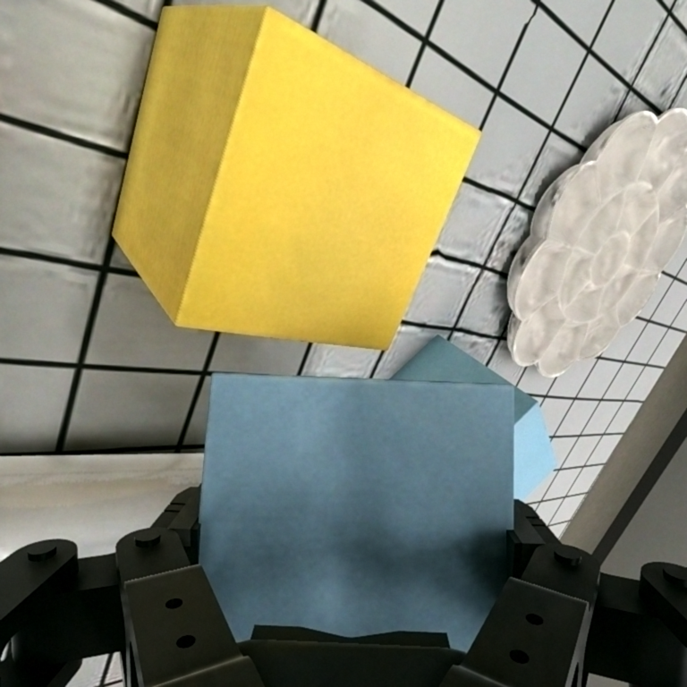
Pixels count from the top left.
Operator: Given 160 millimeters, is the white plastic paint palette at [571, 268] nearer the camera than that? Answer yes or no.
Robot: no
Operator: In the actual world, the yellow foam cube at [299, 132] is how far from the white plastic paint palette at [571, 268] in mm?
Robot: 255
Operator: How far back from the lens is the yellow foam cube at [299, 132] in mm?
Robot: 117
Operator: Compare the depth of the spot at pixel [592, 452] and the spot at pixel [373, 71]; which is closer to the camera?
Robot: spot at pixel [373, 71]
Operator: Which of the spot at pixel [213, 2] and the spot at pixel [296, 620] is at the front, depth-wise?
Robot: spot at pixel [296, 620]
